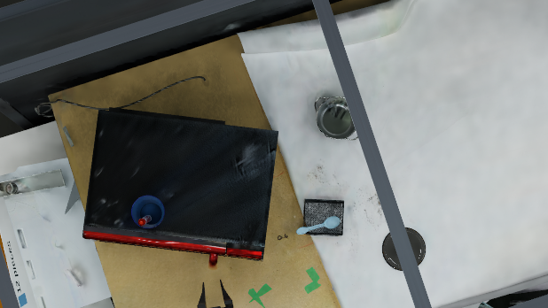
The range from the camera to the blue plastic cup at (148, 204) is 416 centimeters.
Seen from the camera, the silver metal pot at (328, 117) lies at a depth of 448 centimeters.
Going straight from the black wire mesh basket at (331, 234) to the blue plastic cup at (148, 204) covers 55 centimeters.
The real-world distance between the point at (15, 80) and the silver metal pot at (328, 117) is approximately 88 centimeters.
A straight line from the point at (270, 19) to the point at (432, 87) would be 51 centimeters long.
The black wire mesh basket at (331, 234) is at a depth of 439 centimeters.
